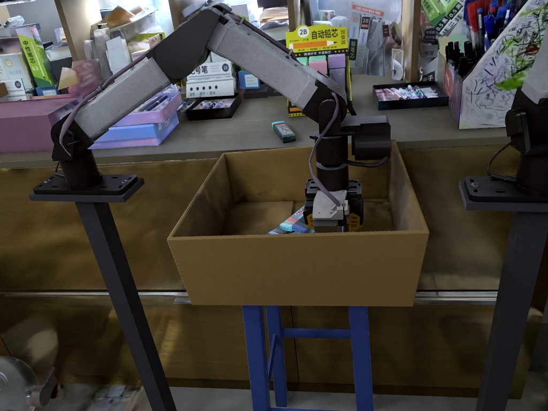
Q1. What distance is the tall green box at x=36, y=51 from the camera at?
A1. 136 cm

Q2. Give me the depth of point x=170, y=393.
A2. 119 cm

Q3. Which one is less deep in the scene, point x=502, y=17 or point x=17, y=356?
A3. point x=502, y=17

Q4. what is distance of point x=469, y=55 to the camera
A4. 102 cm

Q5. nearer the camera? point x=488, y=312 or point x=340, y=389
A5. point x=488, y=312

Q6. How far is point x=170, y=393 to point x=340, y=389?
A6. 50 cm

Q7. How far is the tall green box at x=36, y=51 away from point x=488, y=312?
A7. 151 cm

